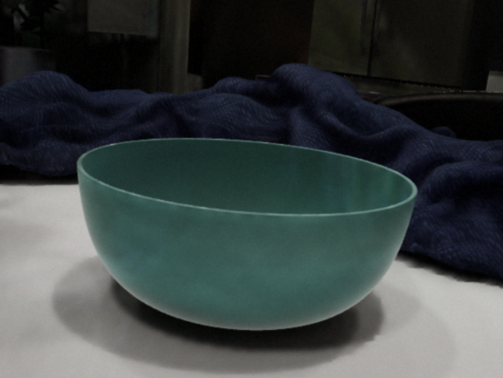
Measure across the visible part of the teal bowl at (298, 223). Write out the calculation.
True span: about 14.0 cm
Opposite edges: (85, 220), (399, 249)
Apparent span = sqrt((399 - 85)^2 + (249 - 220)^2) = 315 px
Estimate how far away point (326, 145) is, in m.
0.55
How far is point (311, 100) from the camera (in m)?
0.59
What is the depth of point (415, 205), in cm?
46.3
